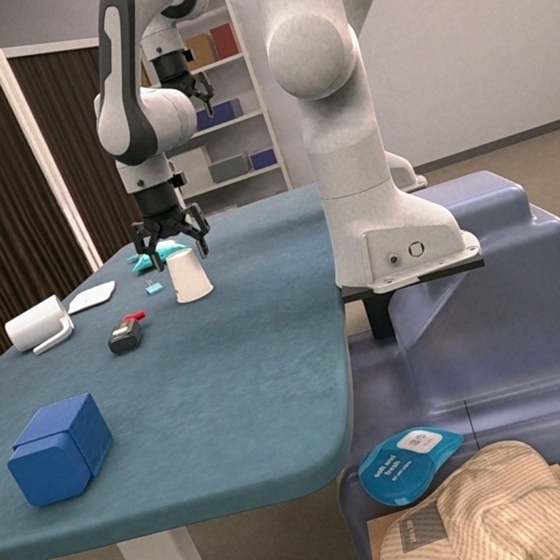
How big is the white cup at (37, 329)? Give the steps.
True size ≈ 12.7 cm
Endpoints: (13, 344), (66, 312)
Apparent size = √((66 − 13)² + (344 − 312)²) = 62 px
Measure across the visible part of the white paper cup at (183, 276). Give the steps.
True size ≈ 6.1 cm
Endpoints: (172, 280), (202, 270)
Apparent size = √((202 − 172)² + (280 − 270)²) = 32 px
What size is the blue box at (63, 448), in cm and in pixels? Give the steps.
True size ≈ 11.4 cm
Endpoints: (12, 475), (107, 426)
Apparent size = √((107 − 12)² + (475 − 426)²) = 107 px
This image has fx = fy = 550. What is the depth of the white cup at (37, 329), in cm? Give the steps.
Distance = focal length × true size ÷ apparent size = 550 × 12.7 ÷ 62 = 112.7 cm
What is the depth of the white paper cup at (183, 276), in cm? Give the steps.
Distance = focal length × true size ÷ apparent size = 550 × 6.1 ÷ 32 = 104.8 cm
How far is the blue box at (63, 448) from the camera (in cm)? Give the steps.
Distance = focal length × true size ÷ apparent size = 550 × 11.4 ÷ 107 = 58.6 cm
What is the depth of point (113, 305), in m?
1.208
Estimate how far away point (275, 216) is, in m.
1.510
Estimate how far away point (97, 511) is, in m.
0.529
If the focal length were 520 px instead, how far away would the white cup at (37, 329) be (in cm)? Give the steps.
Distance = focal length × true size ÷ apparent size = 520 × 12.7 ÷ 62 = 106.5 cm
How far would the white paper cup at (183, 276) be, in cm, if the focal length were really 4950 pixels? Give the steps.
Distance = focal length × true size ÷ apparent size = 4950 × 6.1 ÷ 32 = 943.6 cm
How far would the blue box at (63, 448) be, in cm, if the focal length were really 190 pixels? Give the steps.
Distance = focal length × true size ÷ apparent size = 190 × 11.4 ÷ 107 = 20.2 cm
